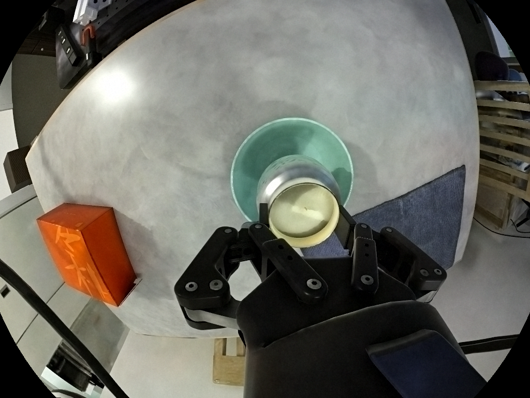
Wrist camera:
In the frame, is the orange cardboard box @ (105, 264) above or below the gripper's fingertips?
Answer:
below
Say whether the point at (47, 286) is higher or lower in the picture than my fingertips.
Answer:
lower
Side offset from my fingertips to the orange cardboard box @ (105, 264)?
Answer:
35.0 cm to the left
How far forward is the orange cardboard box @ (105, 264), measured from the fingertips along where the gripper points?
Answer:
6.3 cm
